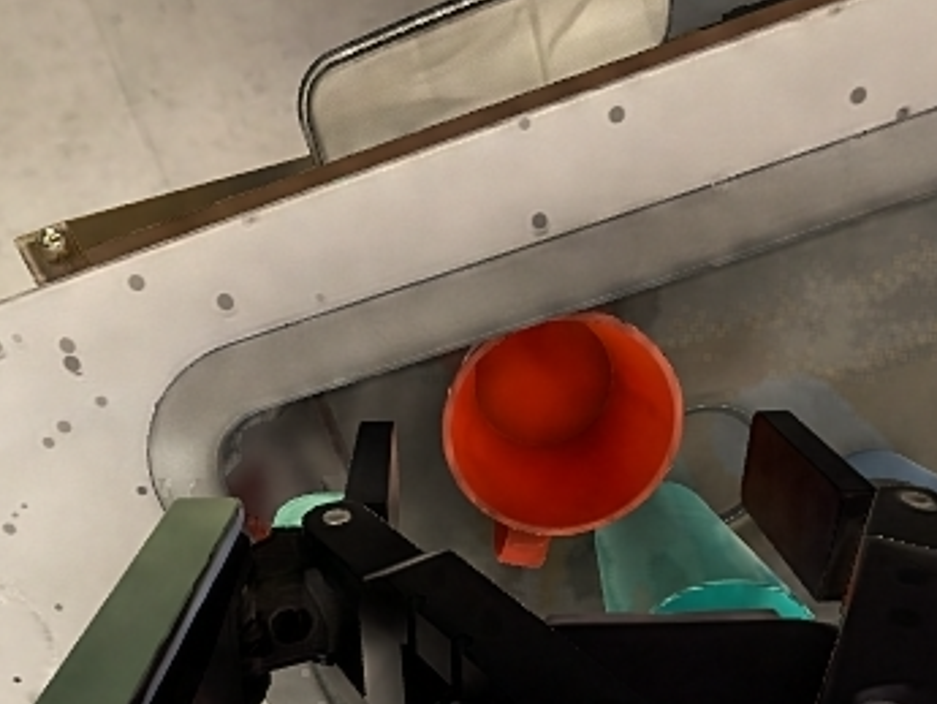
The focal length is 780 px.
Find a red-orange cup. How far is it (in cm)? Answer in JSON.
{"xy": [593, 387], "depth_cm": 22.4}
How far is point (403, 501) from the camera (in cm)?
24.3
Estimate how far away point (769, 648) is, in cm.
8.9
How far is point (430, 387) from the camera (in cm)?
22.7
